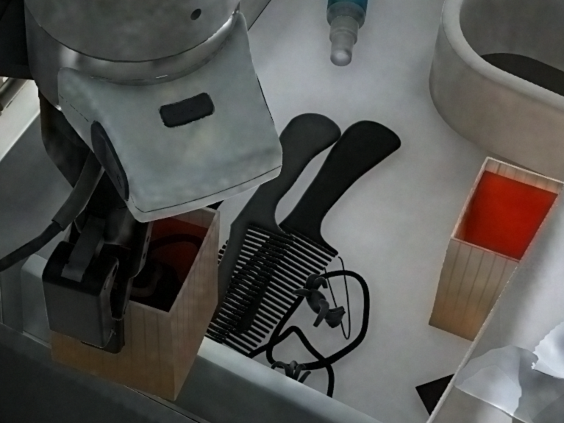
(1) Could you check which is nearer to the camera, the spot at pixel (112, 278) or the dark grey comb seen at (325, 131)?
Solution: The spot at pixel (112, 278).
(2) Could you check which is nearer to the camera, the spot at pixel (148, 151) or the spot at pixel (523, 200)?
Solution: The spot at pixel (148, 151).
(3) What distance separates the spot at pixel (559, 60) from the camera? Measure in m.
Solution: 1.44 m.
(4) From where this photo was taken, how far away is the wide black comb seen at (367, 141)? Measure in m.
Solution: 1.36 m.
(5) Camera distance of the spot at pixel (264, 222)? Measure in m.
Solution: 1.31 m.
